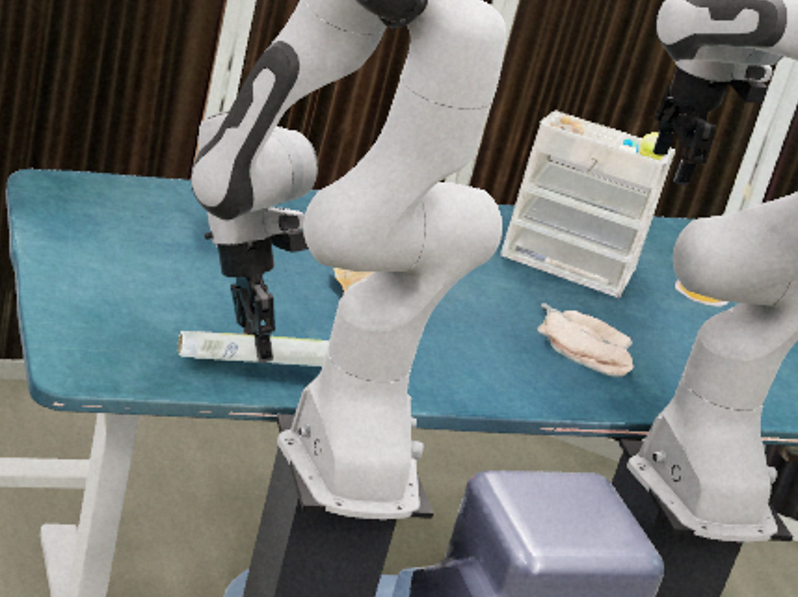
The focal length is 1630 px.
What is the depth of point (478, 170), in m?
3.461
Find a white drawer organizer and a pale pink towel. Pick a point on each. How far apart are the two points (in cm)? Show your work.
White drawer organizer: at (590, 198), depth ≈ 265.9 cm
Pale pink towel: at (560, 328), depth ≈ 249.8 cm
Offset in the image plane ≈ 22.7 cm
Depth offset = 265.9 − 249.8 = 16.1 cm
Distance = √(offset in the image plane² + depth offset²) = √(22.7² + 16.1²) = 27.8 cm
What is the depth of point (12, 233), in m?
2.546
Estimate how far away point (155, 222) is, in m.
2.657
